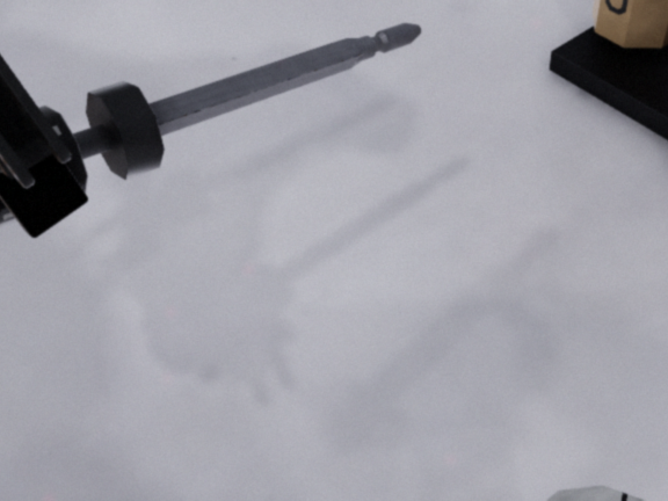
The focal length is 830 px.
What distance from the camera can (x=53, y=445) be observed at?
0.977 ft

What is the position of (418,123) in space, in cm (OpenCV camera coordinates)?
(4.0, -6.0, 39.4)

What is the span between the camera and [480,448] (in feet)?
0.925

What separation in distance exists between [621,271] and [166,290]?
18.2 cm

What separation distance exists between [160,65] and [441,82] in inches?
5.87

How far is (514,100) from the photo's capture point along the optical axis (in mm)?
399

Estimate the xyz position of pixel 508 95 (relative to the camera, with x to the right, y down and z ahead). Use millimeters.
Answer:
(85, -75, 401)

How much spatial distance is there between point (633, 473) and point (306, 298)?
136 mm

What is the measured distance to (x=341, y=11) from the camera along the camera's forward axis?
1.512 feet

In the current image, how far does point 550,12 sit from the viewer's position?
44.3cm

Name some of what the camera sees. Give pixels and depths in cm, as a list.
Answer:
- spindle [125,137]: 24.0 cm

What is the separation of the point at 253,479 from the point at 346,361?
5.6 cm

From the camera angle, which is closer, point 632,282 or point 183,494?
point 183,494

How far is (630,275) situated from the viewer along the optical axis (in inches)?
12.75

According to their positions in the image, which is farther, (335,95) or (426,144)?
(335,95)

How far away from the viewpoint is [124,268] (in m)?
0.350

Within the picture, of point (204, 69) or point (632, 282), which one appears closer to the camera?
point (632, 282)

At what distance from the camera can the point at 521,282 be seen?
32.6 cm
